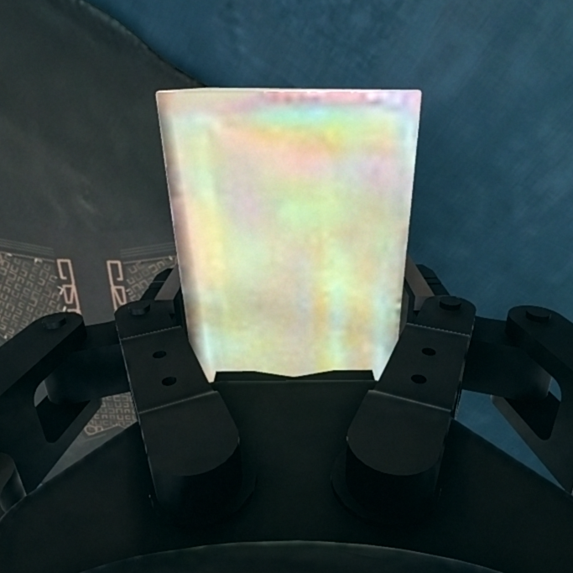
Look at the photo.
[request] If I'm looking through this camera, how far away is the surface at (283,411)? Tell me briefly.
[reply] Roughly 79 mm from the viewpoint.
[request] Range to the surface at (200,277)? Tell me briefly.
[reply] Roughly 120 mm.
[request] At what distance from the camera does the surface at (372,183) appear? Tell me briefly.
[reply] The depth is 110 mm.
